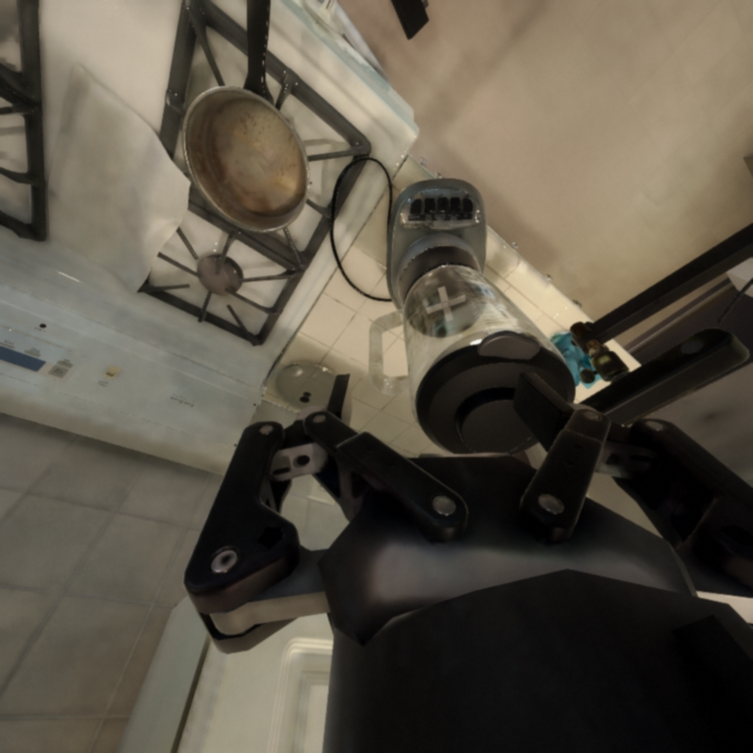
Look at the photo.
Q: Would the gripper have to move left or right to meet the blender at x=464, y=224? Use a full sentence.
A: Horizontally, the blender at x=464, y=224 is offset from the gripper to the right.
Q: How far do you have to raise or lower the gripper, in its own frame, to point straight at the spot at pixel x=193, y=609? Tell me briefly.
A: The gripper should go 30.7 centimeters down.
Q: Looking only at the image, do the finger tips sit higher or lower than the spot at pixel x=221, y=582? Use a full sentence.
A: In the image, the finger tips appear higher than the spot at pixel x=221, y=582.
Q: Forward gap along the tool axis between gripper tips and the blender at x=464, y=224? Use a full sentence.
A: Depth-wise, along the approach, the blender at x=464, y=224 lies in front of the fingers by 33.5 centimeters.
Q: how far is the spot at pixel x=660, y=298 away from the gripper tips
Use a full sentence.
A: The straight-line distance between the gripper tips and the spot at pixel x=660, y=298 is 37.8 centimeters.
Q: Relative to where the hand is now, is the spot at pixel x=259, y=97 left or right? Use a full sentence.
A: The lateral correction needed for the spot at pixel x=259, y=97 is to the left.
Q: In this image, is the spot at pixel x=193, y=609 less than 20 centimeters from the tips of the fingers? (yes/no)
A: no
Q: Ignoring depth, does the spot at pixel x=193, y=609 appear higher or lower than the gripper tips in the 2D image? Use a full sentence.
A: The spot at pixel x=193, y=609 is lower in the 2D image.
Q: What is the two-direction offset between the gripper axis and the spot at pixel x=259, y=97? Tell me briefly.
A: Go 16.8 centimeters to the left and 20.8 centimeters up.
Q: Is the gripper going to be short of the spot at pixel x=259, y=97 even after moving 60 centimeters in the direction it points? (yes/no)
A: no
